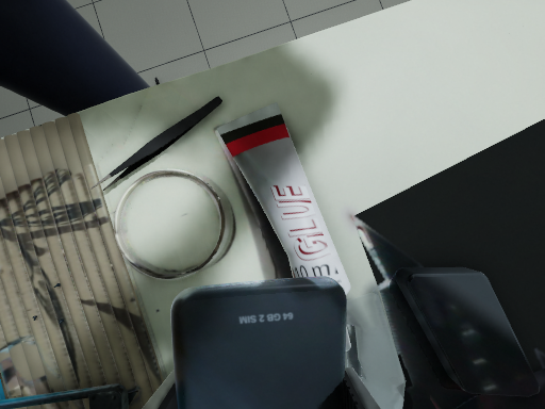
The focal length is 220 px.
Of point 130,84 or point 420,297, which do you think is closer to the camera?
point 420,297

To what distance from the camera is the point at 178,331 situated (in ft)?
0.298

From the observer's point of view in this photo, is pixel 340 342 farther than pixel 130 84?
No

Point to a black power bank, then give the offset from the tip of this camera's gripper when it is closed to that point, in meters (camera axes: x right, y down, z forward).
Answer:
[462,326], offset (0.137, -0.011, 0.026)

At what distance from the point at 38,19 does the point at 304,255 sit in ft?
1.527

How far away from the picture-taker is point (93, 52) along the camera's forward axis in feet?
1.231

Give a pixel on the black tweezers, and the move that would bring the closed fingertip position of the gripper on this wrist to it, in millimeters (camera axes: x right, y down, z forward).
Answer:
[136, 162], offset (-103, -129, 47)

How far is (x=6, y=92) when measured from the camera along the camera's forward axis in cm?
94.4

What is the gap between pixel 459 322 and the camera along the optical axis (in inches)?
5.91

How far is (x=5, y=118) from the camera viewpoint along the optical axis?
0.938m

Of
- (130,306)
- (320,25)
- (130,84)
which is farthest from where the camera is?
(320,25)

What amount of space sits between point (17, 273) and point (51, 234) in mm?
39

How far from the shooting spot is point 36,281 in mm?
166

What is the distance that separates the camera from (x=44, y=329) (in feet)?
0.544

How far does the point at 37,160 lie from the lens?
17.1 cm

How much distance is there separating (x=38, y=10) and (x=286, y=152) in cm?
41.4

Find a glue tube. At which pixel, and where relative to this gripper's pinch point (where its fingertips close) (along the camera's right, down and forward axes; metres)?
[293,215], offset (0.018, -0.089, 0.018)

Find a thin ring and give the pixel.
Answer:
(136, 263)

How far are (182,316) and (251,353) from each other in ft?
0.114

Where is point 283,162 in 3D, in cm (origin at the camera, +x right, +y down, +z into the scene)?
(0.8, -3.0, 15.5)

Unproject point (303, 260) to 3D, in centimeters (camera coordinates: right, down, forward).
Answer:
(2.0, 3.5, 13.5)
